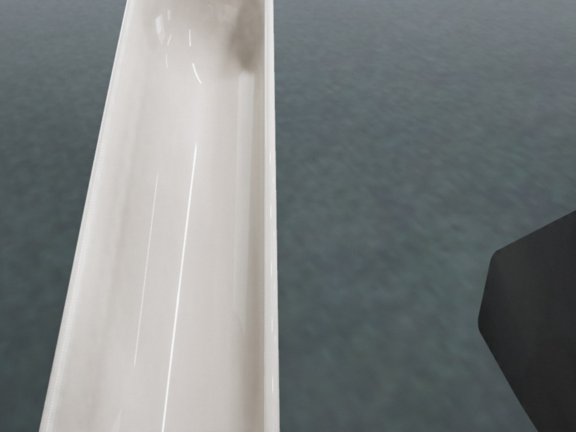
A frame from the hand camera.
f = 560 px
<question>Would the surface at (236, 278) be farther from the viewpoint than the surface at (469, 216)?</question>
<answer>no</answer>
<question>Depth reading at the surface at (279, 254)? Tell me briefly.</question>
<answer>The surface at (279, 254) sits about 187 millimeters away.</answer>
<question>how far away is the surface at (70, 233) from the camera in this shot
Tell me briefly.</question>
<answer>Somewhere near 193 millimeters.</answer>
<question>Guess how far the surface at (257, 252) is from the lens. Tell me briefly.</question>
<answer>Depth: 92 millimeters.</answer>
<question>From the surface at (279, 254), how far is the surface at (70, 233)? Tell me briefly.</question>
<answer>Roughly 74 millimeters in a straight line.</answer>
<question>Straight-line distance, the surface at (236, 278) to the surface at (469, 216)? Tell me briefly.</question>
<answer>Looks like 134 millimeters.</answer>
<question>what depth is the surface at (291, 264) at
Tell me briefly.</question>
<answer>184 millimeters.</answer>
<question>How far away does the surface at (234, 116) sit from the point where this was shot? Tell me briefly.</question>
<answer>117 millimeters from the camera.</answer>
